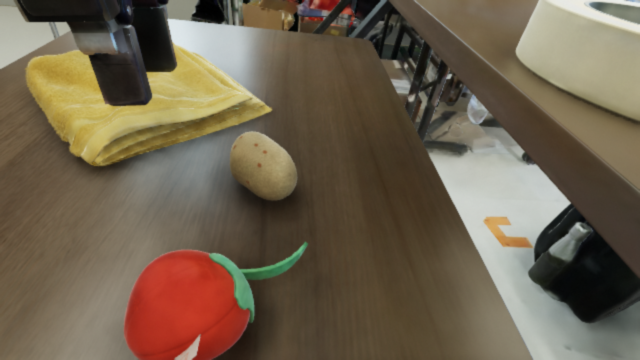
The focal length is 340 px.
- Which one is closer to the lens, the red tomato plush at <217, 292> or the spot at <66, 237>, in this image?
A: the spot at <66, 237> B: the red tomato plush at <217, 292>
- B
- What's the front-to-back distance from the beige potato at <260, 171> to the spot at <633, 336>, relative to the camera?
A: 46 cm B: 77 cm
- B
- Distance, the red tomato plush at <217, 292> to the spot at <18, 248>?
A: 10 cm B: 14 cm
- B
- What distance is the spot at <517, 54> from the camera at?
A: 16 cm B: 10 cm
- A
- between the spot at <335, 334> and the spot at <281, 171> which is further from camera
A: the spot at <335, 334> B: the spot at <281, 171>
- B
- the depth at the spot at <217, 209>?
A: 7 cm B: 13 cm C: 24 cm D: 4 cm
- C
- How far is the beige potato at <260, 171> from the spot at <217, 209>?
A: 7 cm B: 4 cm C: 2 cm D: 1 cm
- B
